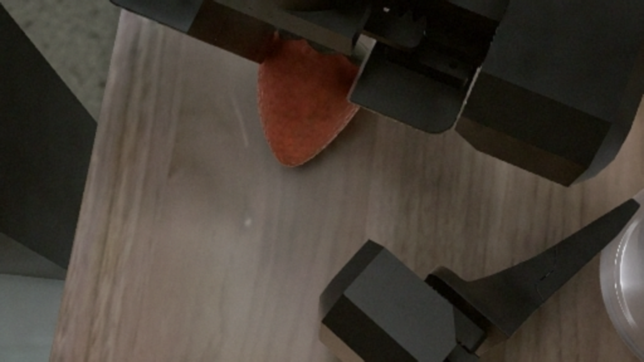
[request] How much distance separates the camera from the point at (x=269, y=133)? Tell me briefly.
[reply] Approximately 32.3 centimetres.
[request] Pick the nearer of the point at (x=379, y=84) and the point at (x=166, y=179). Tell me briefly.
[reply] The point at (x=379, y=84) is nearer.
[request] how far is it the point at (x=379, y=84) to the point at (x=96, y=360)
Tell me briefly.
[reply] Straight line: 15.6 centimetres.
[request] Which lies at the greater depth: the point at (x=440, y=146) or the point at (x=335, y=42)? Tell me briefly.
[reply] That would be the point at (x=440, y=146).
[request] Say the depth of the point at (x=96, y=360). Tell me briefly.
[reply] That's 32.0 centimetres.
